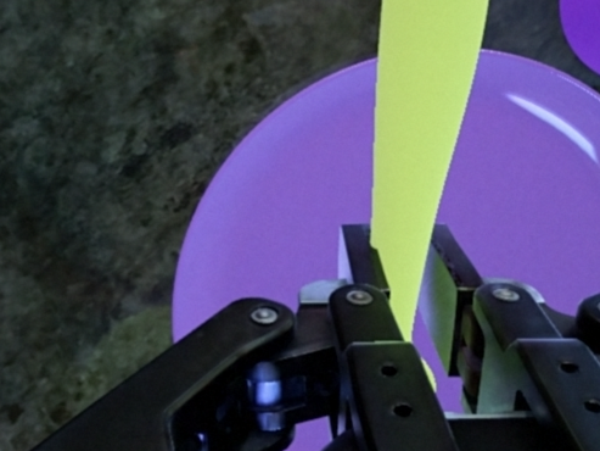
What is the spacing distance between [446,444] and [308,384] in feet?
0.141

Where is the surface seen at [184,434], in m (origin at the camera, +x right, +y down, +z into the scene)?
(-0.017, 0.031, 0.101)

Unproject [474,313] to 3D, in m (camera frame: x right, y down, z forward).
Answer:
(0.035, 0.018, 0.135)

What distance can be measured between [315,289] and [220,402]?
33 millimetres

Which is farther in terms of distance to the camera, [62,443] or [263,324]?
[263,324]

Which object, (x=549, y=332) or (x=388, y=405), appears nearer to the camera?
(x=388, y=405)

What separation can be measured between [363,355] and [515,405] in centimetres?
2.6

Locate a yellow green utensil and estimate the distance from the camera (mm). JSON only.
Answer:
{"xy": [435, 78], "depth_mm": 136}

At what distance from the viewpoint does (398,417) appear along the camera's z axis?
0.293 ft

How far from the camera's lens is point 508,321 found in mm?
120

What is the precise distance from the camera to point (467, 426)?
9.8 centimetres

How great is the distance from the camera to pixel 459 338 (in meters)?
0.141

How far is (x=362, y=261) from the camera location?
0.488 feet

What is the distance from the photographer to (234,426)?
0.128 meters

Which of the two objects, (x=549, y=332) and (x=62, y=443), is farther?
(x=549, y=332)

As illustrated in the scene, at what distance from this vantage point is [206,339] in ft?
0.375

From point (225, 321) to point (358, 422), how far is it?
0.120 ft

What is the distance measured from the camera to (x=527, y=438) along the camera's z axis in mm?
95
